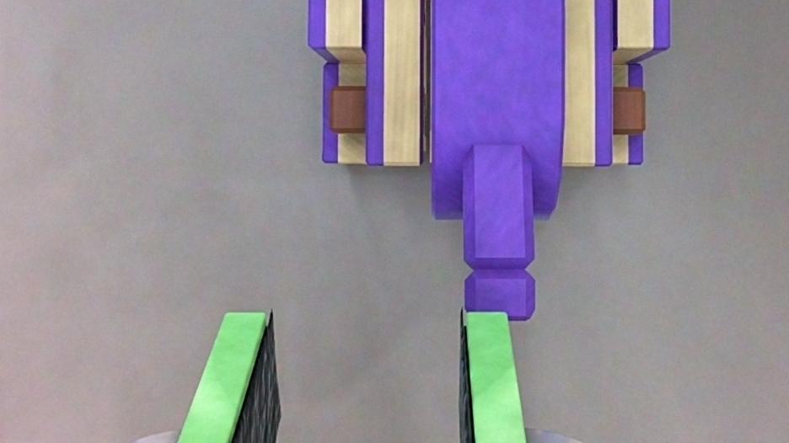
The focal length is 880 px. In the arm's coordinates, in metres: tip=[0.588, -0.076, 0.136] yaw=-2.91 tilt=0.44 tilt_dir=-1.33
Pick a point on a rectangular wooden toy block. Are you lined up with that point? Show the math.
Rectangular wooden toy block: at (645, 2)
Where the gripper would land: (406, 245)
Gap right in the picture ≈ 0.069 m
Gap up in the picture ≈ 0.076 m
Picture right, in the arm's axes = (cos(yaw), sin(yaw)) = (cos(-2.91), sin(-2.91)) = (-0.973, -0.230)
Picture up, in the arm's axes = (-sin(yaw), cos(yaw)) = (0.230, -0.973)
Move = gap right × picture right + gap up × picture up = 0.069 × (-0.973, -0.230) + 0.076 × (0.230, -0.973) = (-0.050, -0.090) m
New position = tip + move = (0.588, -0.076) + (-0.050, -0.090) = (0.538, -0.166) m
Length of the move = √((-0.050)² + (-0.090)²) = 0.103 m
Lined up (within 0.02 m)? 0.103 ≥ 0.02, so no
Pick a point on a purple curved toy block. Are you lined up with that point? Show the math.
Purple curved toy block: at (485, 101)
Where the gripper would land: (406, 245)
Gap right in the picture ≈ 0.024 m
Gap up in the picture ≈ 0.048 m
Picture right, in the arm's axes = (cos(yaw), sin(yaw)) = (cos(-2.91), sin(-2.91)) = (-0.973, -0.230)
Picture up, in the arm's axes = (-sin(yaw), cos(yaw)) = (0.230, -0.973)
Move = gap right × picture right + gap up × picture up = 0.024 × (-0.973, -0.230) + 0.048 × (0.230, -0.973) = (-0.012, -0.052) m
New position = tip + move = (0.588, -0.076) + (-0.012, -0.052) = (0.576, -0.128) m
Length of the move = √((-0.012)² + (-0.052)²) = 0.053 m
Lined up (within 0.02 m)? 0.053 ≥ 0.02, so no
